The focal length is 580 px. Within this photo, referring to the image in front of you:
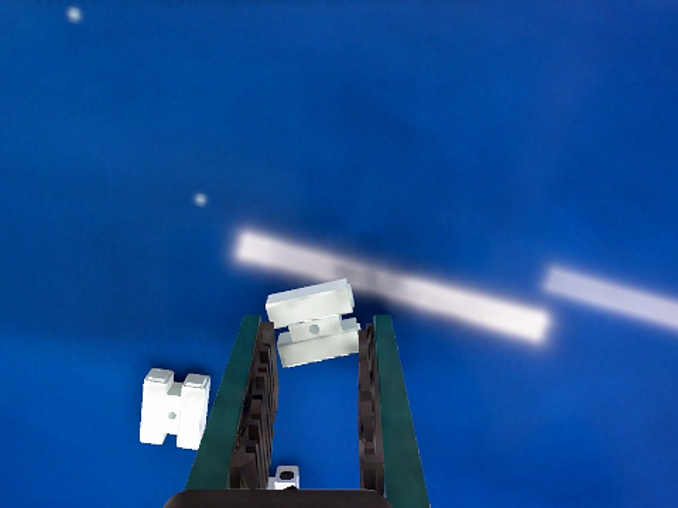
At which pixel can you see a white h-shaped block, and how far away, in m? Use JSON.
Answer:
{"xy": [318, 342], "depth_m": 0.143}

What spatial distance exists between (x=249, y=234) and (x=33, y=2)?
0.078 meters

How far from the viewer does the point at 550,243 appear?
16.1 centimetres

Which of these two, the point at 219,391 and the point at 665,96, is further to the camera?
the point at 665,96

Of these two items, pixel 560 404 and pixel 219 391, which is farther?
pixel 560 404

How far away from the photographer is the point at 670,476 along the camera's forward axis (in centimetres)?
18.3

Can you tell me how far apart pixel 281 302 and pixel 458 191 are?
0.057 m

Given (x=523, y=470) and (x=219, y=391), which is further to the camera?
(x=523, y=470)

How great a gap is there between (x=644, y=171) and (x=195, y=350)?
0.135 metres

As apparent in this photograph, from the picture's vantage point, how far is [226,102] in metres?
0.152

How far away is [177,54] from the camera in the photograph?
5.84 inches

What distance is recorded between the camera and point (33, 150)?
0.155 metres

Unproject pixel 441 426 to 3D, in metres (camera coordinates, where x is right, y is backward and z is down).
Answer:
(0.031, -0.178, 0.053)

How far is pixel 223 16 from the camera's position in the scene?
0.478ft

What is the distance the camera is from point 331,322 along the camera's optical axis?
0.142 metres

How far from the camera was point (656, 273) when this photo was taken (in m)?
0.164

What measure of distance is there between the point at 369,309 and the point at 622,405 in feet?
0.272

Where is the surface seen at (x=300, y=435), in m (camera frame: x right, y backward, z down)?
(-0.012, -0.179, 0.056)
